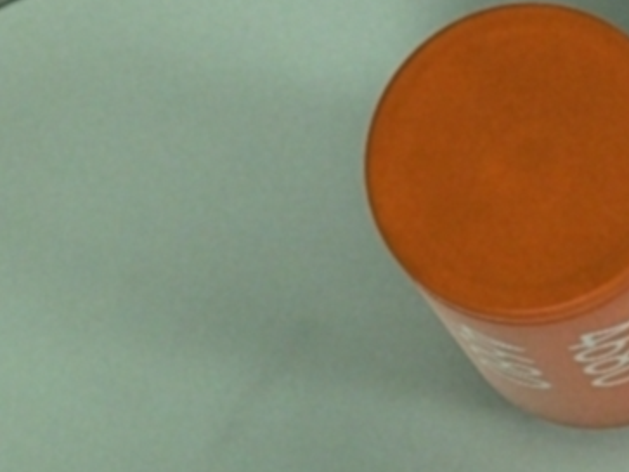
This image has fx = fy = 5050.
> Given 50 cm, is the spot at 418,153 nearer the camera than that? Return a boolean.
False
> Given 40 cm, is the orange cylinder seen at 531,162 nearer the camera than that? Return a boolean.
False
> Given 30 cm, is the spot at 553,45 nearer the camera than that? Return a boolean.
False
> Given 100 cm, is the spot at 212,367 nearer the camera than that? Return a boolean.
True
> Given 120 cm, is the spot at 255,98 nearer the camera than that? Return a boolean.
True
> Given 170 cm, is the spot at 184,61 nearer the camera than that? Return a boolean.
True
